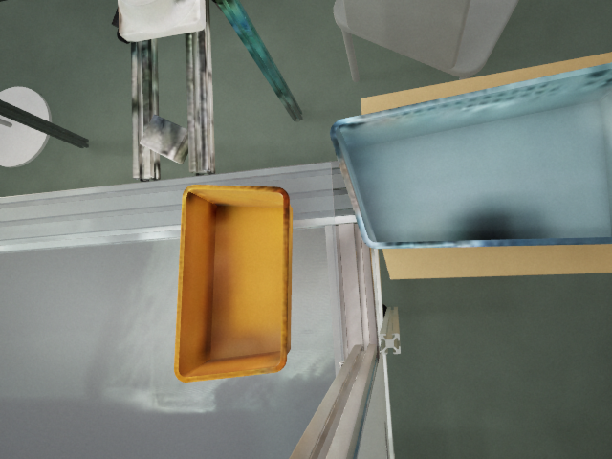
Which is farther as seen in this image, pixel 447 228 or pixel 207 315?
pixel 207 315

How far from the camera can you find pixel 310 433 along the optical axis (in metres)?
0.27

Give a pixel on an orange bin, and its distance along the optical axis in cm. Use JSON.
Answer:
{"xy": [212, 282], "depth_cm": 64.6}

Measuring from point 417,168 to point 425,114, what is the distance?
80 millimetres

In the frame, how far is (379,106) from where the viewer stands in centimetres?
59.3

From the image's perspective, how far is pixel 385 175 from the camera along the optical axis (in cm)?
58.0

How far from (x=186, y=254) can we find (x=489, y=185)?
0.39m

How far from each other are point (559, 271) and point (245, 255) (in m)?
0.40

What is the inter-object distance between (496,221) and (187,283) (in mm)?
392

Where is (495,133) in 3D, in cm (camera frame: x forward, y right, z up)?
(55.9, 23.4, 11.8)

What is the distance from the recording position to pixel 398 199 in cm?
57.4

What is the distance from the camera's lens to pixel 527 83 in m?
0.48

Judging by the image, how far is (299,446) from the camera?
9.67 inches

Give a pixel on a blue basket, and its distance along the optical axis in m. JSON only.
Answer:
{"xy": [486, 157], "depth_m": 0.558}

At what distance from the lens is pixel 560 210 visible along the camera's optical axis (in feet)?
1.75

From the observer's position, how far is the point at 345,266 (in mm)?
622

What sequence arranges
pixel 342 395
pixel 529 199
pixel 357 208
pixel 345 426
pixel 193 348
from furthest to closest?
pixel 193 348
pixel 529 199
pixel 357 208
pixel 342 395
pixel 345 426

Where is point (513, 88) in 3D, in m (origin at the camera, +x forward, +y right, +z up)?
(0.480, 0.220, 0.149)

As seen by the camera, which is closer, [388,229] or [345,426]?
[345,426]
